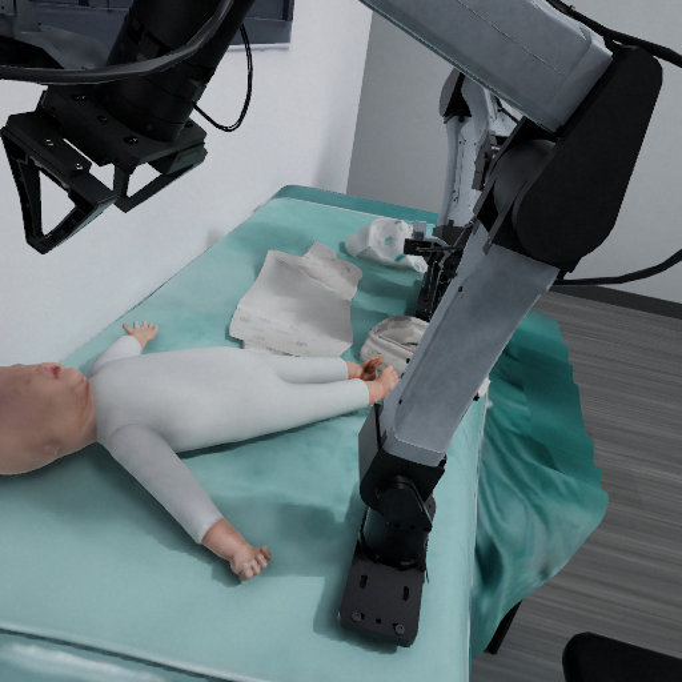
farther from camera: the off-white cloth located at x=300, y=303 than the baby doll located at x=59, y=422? Yes
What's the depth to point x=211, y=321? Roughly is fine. The distance from the camera to point x=211, y=321 is 94cm.
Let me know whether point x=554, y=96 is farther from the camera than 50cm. No
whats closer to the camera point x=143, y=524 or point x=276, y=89 Between point x=143, y=524 and point x=276, y=89, the lens is nearest to point x=143, y=524.
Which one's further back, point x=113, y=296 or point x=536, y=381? Comparing how far point x=113, y=296 and point x=536, y=381 are from the camera, the farther is point x=536, y=381.
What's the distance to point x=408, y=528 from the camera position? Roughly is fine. The range from the camera to point x=408, y=528 is 50cm.
